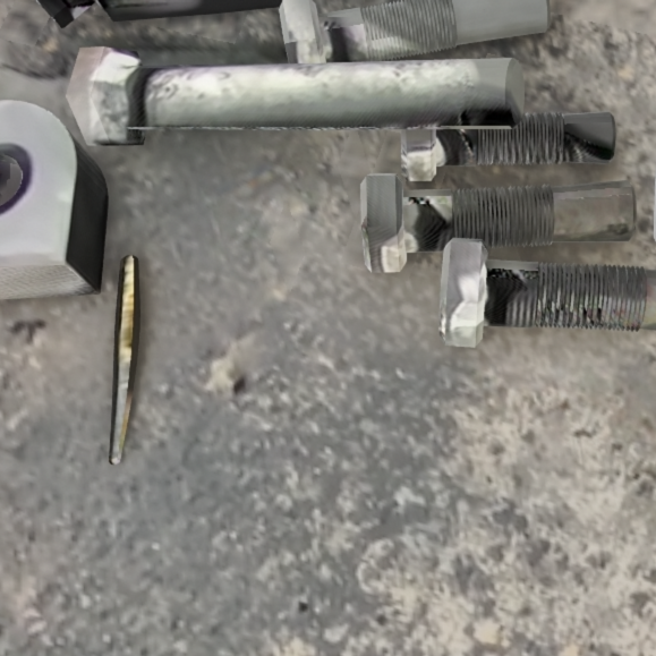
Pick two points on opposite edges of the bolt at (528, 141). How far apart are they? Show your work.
Physical span ~ 16.3 cm
Opposite edges: (401, 154), (616, 133)
Span in the image = sqrt((616 - 401)**2 + (154 - 133)**2) = 216 px
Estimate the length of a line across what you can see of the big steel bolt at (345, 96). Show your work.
Physical span ~ 34.2 cm
Opposite edges: (65, 96), (524, 96)
Span in the image = 524 - 65 = 459 px
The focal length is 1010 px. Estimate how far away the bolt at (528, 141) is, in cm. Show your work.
Distance = focal length * physical span / span in the image = 1010 * 16.3 / 216 = 76.2 cm
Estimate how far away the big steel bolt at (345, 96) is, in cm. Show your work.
Distance = focal length * physical span / span in the image = 1010 * 34.2 / 459 = 75.3 cm
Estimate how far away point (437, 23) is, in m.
0.791
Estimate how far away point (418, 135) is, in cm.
74.2
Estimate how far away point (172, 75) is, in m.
0.744
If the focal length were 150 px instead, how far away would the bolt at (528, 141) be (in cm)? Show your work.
Distance = focal length * physical span / span in the image = 150 * 16.3 / 216 = 11.3 cm
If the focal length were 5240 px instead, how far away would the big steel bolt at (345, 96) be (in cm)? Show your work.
Distance = focal length * physical span / span in the image = 5240 * 34.2 / 459 = 390.4 cm
